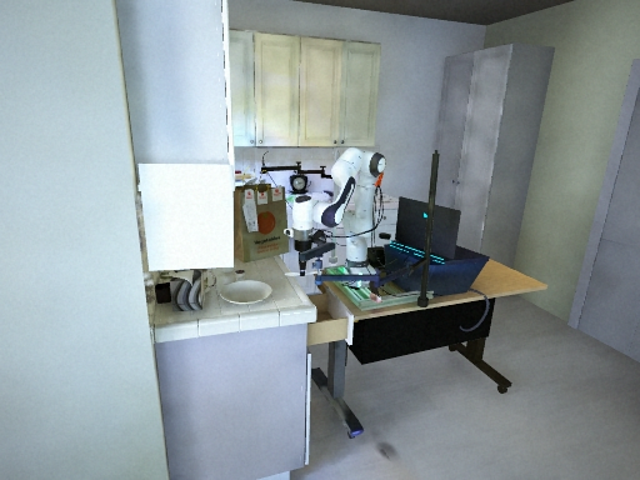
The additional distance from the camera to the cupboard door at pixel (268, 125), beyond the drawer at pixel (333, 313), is 1.46 m.
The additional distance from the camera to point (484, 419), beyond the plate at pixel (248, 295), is 0.64 m.
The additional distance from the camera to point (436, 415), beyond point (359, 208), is 0.36 m.
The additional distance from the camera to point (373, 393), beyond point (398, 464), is 0.50 m.
